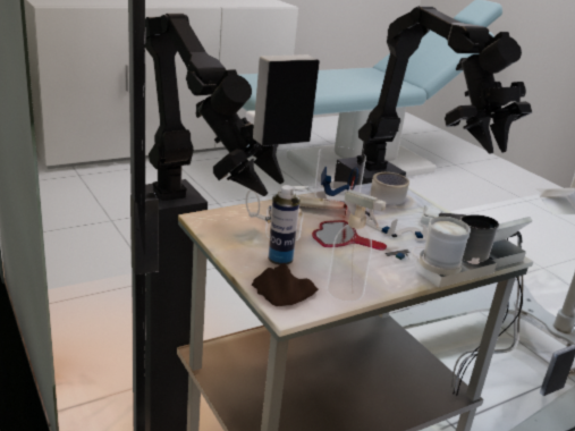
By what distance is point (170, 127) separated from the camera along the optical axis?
56.28 inches

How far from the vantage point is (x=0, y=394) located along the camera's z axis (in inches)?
78.19

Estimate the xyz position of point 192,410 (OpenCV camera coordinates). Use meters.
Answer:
(-0.239, 0.488, 1.613)

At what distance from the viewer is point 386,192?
157.4 cm

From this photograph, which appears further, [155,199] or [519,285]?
[519,285]

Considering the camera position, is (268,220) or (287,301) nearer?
(287,301)

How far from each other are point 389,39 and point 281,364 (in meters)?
0.880

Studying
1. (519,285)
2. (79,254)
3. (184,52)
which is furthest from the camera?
(79,254)

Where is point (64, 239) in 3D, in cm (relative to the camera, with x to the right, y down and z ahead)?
(-100.2, 10.9, 286.2)

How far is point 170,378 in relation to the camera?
169.3 centimetres

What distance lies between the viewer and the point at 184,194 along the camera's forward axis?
1513 mm

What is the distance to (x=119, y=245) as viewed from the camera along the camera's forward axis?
286.5 cm

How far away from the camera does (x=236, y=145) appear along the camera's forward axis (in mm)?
1210

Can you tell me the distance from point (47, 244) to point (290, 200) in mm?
1921

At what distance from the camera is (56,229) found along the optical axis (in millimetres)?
2936

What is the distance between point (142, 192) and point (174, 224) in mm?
671

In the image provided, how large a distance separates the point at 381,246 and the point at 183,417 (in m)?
0.803
